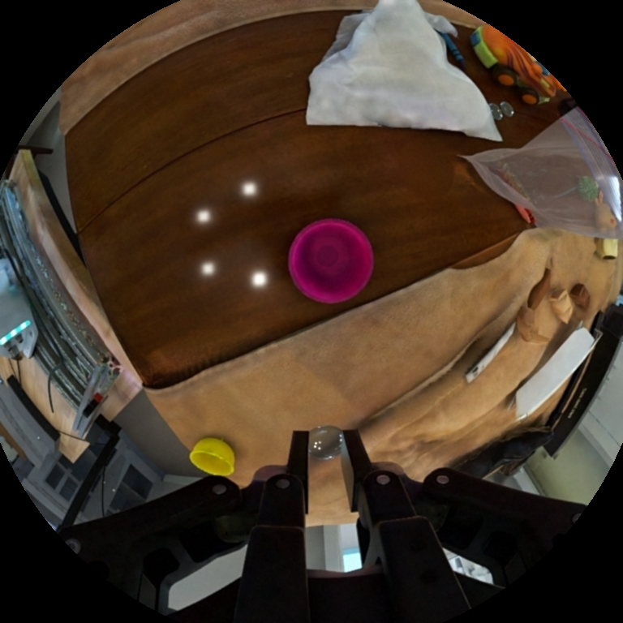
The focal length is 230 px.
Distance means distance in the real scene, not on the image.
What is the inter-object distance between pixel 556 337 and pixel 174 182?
1.825 feet

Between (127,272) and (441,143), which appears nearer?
(441,143)

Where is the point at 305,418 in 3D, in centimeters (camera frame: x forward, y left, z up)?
(24.1, 0.7, -12.0)

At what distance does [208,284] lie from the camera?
7.57 inches

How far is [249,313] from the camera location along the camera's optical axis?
20.4cm

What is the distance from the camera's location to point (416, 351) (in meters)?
0.213

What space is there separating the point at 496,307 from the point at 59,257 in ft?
1.993

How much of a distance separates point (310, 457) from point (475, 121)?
42.4cm

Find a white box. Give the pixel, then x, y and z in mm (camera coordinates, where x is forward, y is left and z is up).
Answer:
[544, 385], at (196, -327, -104)

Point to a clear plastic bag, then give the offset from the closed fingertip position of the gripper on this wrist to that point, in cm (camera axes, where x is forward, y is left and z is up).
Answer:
(530, 174), offset (-1.2, -14.2, 15.8)

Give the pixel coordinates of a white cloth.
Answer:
(360, 74)

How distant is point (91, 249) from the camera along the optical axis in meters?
0.169

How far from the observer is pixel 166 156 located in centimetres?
14.6

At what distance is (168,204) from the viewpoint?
164 millimetres

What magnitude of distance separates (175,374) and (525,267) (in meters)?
0.416

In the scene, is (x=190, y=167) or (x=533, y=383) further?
(x=533, y=383)

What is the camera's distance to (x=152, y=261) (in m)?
0.181

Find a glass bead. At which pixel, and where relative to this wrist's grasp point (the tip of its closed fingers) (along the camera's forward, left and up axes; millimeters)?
[328, 440], offset (-7, -1, 8)

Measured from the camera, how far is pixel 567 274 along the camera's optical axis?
18.6 cm

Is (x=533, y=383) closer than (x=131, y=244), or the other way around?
(x=131, y=244)

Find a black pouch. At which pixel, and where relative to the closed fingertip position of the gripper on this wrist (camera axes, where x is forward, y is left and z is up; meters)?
(494, 451), offset (0.172, -0.322, -0.186)

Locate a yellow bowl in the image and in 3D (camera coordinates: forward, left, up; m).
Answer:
(221, 461), at (0.262, 0.125, -0.209)

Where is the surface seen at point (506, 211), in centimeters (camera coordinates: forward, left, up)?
(17.0, -20.8, 10.7)
